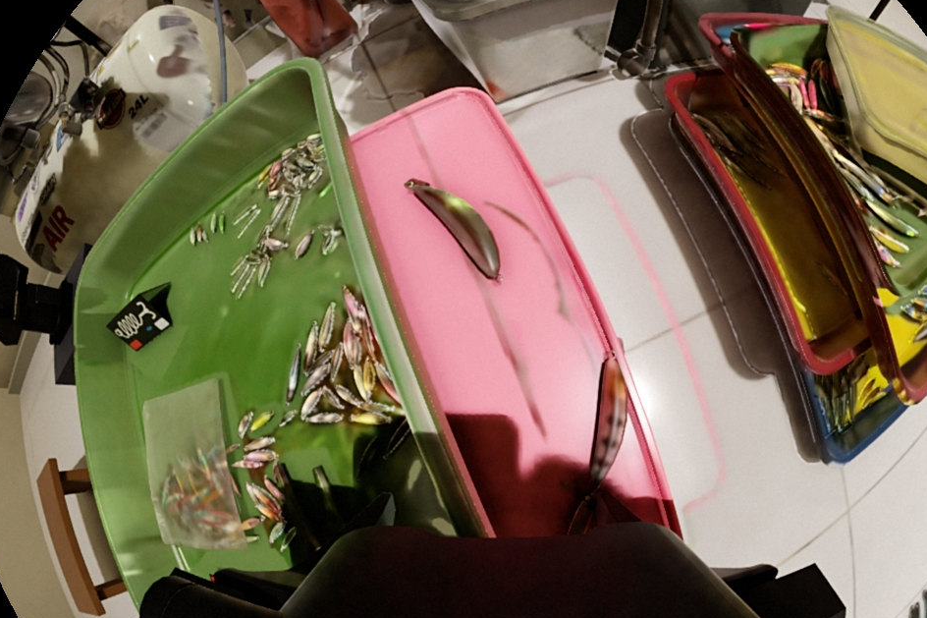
* **the point at (299, 97) vertical offset from gripper line, gripper frame:** 19.0 centimetres up
* **fingertips to the red tray at (899, 351):** 39.5 centimetres right; 4.0 centimetres up; 7.8 centimetres forward
* **required lateral move for the large translucent box at (526, 53):** right
* **the clear plastic pouch at (183, 421) distance (gripper tips):** 19.3 centimetres
